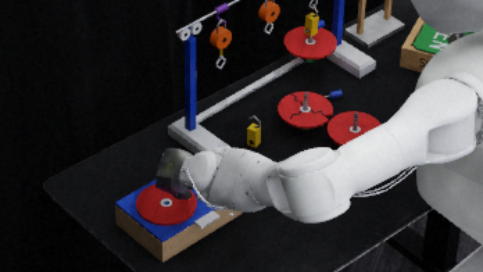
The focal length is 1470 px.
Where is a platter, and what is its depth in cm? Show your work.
Location: (329, 42)
Opposite edges: (284, 43), (337, 43)
Span in pixels = 337 − 284 = 53 px
True span ≈ 12.3 cm
Distance = focal length × true span ÷ span in pixels = 1470 × 12.3 ÷ 53 = 341.2 cm
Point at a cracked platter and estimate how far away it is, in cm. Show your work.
Location: (293, 111)
Opposite edges: (277, 110), (332, 110)
Span in pixels = 332 − 277 = 55 px
True span ≈ 12.4 cm
Distance = focal length × true span ÷ span in pixels = 1470 × 12.4 ÷ 55 = 331.4 cm
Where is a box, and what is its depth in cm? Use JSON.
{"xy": [163, 249], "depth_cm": 296.4}
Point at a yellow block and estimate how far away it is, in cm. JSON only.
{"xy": [253, 135], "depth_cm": 325.7}
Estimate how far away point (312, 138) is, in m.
3.315
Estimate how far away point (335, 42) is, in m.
3.458
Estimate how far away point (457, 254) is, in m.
4.110
